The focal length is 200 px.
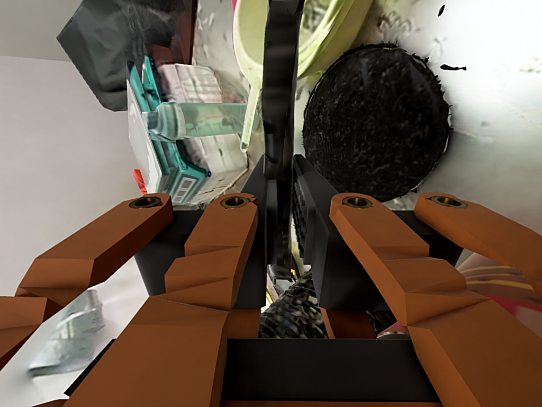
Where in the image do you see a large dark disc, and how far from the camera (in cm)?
(375, 108), 26.1 cm

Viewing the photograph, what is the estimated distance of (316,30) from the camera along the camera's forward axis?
313 millimetres

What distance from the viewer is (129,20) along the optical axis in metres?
0.590

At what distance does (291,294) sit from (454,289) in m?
0.296

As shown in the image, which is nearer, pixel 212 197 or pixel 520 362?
pixel 520 362

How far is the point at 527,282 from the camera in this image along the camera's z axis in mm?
143

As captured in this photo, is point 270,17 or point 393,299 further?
point 270,17

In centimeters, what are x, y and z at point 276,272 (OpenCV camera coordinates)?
(0.3, 3.8, 10.9)

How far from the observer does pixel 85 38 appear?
520 mm

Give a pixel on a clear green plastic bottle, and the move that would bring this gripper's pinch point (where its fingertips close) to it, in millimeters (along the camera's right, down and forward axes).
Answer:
(211, 113), offset (-129, -171, 303)

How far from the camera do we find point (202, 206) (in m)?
1.020

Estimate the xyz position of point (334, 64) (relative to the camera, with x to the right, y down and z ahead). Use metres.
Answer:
(0.092, -0.200, 0.289)

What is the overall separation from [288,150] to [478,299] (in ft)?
0.195

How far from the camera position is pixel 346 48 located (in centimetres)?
27.8

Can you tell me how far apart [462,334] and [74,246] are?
0.047 m

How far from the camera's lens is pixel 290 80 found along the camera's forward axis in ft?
0.227

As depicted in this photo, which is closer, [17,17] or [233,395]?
[233,395]

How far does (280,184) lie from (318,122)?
0.298 m

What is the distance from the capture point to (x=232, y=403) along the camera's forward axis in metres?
0.017
